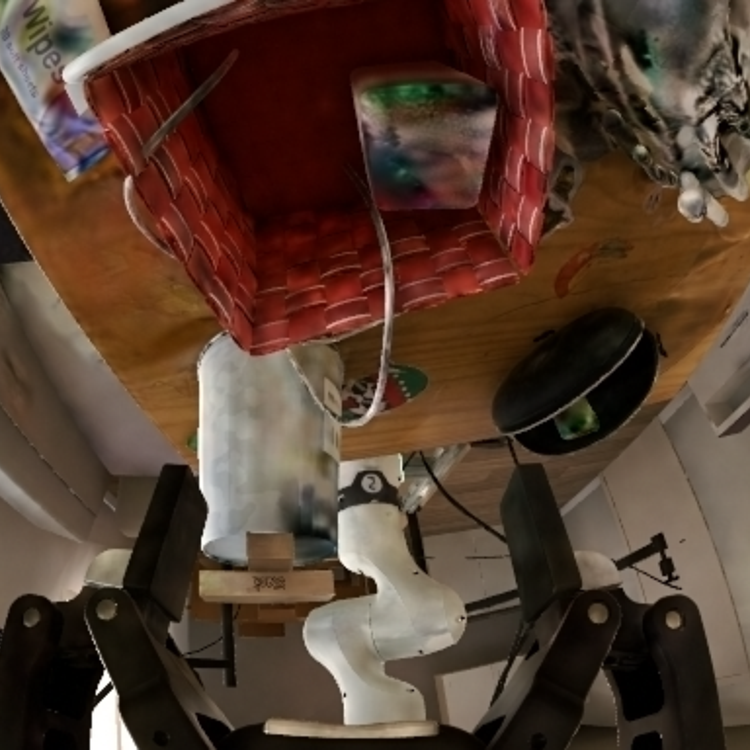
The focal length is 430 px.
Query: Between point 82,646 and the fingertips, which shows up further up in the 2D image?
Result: the fingertips
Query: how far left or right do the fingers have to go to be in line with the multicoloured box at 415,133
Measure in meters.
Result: right by 0.02 meters
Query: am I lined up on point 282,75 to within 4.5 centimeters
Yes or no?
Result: no
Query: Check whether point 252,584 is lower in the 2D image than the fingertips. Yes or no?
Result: yes
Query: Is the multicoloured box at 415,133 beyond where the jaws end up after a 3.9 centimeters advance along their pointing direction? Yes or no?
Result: yes
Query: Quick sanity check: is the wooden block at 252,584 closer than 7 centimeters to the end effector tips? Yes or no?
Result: no
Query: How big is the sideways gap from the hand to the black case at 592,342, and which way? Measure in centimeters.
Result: right by 18 centimeters
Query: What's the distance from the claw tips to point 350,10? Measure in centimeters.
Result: 18 centimeters
